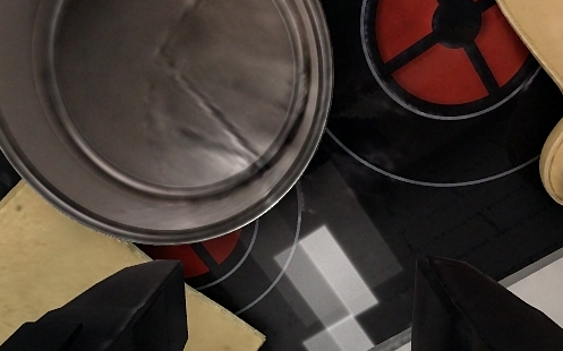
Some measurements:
Any idea how far the silver metal pan @ (147, 91) is from the point at (266, 87)? In millimeters, please.
39 millimetres
Tell me whether the silver metal pan @ (147, 91) is closer to the camera than the point at (30, 343).
no
What distance separates the point at (410, 197) from the camera? In millimeters, please.
178 millimetres
